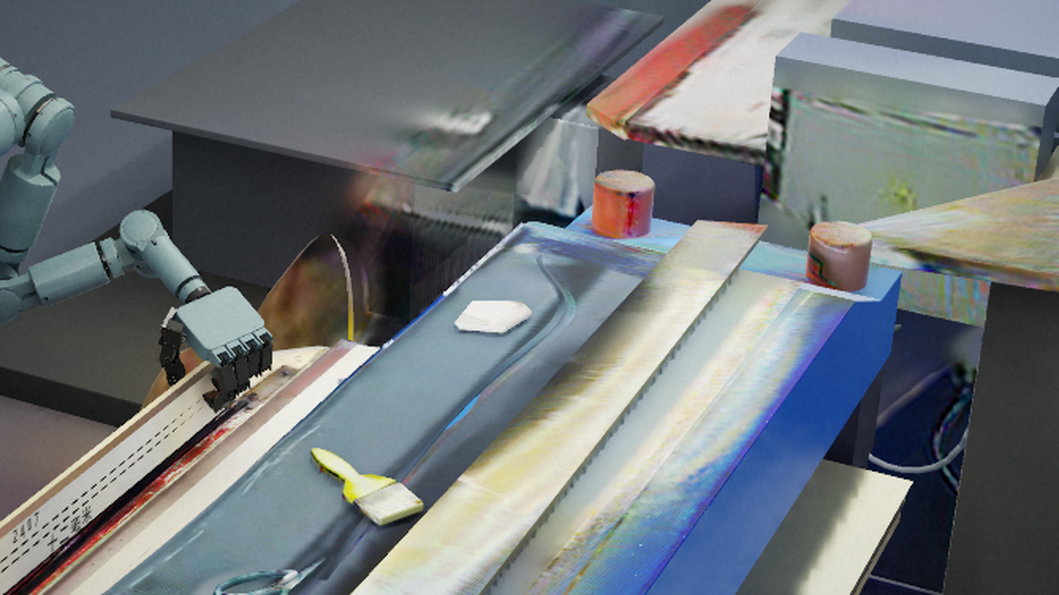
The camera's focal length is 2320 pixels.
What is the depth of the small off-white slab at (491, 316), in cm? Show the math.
Actual span ≈ 9.3 cm
Edges: (459, 316), (528, 316)
Apparent span = 528 - 459 = 69 px
Depth = focal length · actual span / apparent span = 2320 · 9.3 / 69 = 312.7 cm
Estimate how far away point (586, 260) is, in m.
3.268
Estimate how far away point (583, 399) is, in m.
2.851
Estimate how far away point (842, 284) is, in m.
3.374
